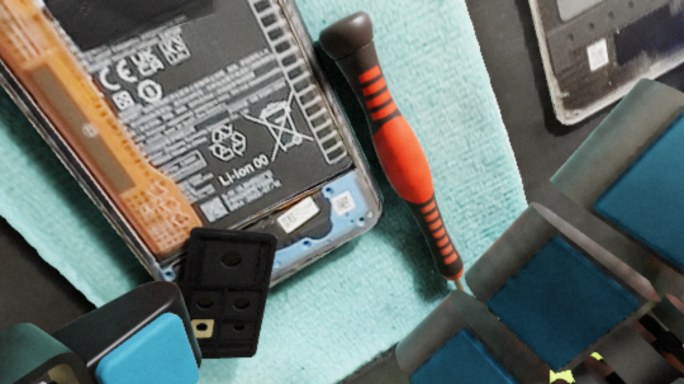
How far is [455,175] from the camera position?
0.437 ft

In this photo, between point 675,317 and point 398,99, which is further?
point 398,99

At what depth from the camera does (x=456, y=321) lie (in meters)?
0.09

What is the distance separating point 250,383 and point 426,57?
0.417 feet

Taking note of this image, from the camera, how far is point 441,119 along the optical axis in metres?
0.12

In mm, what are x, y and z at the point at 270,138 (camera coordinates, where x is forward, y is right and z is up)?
(106, -20, 15)

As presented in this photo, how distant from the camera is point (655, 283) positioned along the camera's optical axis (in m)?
0.19

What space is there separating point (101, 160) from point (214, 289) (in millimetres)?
47

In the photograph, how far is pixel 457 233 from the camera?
0.464 feet

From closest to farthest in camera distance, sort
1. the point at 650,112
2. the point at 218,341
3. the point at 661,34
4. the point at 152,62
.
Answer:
the point at 650,112 → the point at 152,62 → the point at 218,341 → the point at 661,34

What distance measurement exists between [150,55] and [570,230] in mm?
108

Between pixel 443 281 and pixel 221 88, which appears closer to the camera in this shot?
pixel 221 88

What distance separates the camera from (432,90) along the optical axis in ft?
0.40

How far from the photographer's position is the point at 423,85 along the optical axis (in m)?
0.12

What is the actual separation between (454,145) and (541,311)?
65 millimetres

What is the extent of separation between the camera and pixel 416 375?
98 millimetres

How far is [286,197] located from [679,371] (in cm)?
9.6

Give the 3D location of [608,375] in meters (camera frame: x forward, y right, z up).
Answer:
(0.084, 0.059, -0.041)

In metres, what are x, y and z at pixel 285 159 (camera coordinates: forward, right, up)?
(0.109, -0.016, 0.010)

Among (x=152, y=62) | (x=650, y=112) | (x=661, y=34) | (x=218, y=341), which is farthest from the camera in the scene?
(x=661, y=34)

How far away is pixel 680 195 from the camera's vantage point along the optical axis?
6.1 cm

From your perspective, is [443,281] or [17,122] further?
[443,281]

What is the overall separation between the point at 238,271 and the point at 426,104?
0.259ft
